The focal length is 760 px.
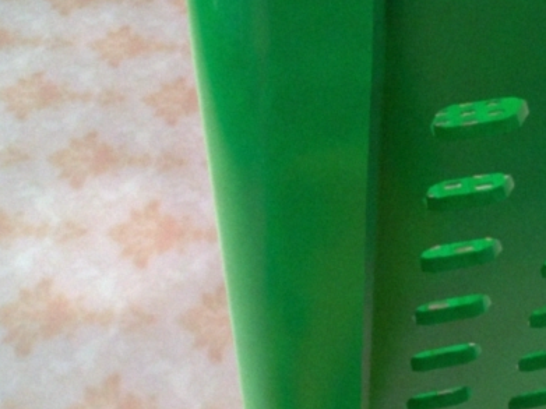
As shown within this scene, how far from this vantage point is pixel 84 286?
0.537 m

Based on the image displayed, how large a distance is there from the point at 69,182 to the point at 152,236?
0.089 metres

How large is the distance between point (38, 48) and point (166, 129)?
0.539ft

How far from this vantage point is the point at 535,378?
0.266ft

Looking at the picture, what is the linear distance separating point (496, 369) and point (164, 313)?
1.496 ft

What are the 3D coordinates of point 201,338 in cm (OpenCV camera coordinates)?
(-4.7, 8.8, 50.7)

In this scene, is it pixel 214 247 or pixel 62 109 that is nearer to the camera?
pixel 214 247

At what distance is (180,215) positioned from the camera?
575 mm

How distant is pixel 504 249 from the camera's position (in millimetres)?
66

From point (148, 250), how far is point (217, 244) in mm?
49

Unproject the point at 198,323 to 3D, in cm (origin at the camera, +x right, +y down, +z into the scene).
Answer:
(-4.9, 7.9, 51.5)

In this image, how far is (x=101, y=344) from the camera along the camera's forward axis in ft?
1.665

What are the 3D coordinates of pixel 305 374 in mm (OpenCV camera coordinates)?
(2, 11, 49)

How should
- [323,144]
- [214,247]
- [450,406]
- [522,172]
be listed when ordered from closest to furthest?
1. [323,144]
2. [522,172]
3. [450,406]
4. [214,247]

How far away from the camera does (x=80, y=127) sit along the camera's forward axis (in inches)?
25.10

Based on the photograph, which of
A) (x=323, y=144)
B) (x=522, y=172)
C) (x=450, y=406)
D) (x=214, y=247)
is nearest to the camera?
(x=323, y=144)

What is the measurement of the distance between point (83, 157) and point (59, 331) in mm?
159

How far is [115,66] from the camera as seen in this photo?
0.687 meters

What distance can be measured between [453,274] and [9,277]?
51.8 cm

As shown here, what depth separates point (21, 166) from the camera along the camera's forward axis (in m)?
0.611

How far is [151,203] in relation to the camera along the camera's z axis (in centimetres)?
58.4

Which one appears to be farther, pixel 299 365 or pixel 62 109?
pixel 62 109

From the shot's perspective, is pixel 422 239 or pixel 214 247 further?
pixel 214 247
